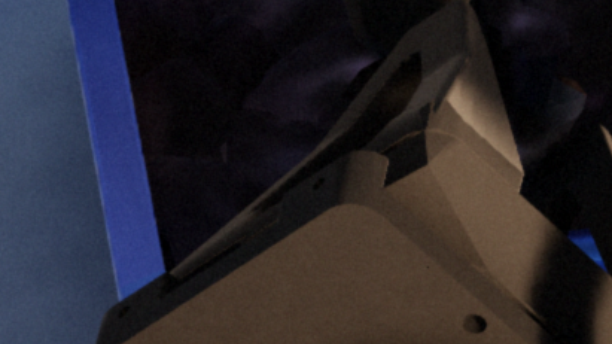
How far away does point [277, 325] sit from the point where this was shot, in m? -> 0.671 m
Estimate the distance from the camera to point [115, 179]. Answer in m. -> 1.713 m
Let me check the distance from point [477, 58] to point [115, 179]. Answer in m. -> 0.996 m
Tell me the distance from the viewpoint to point [560, 33]. Answer in m. -> 1.976 m
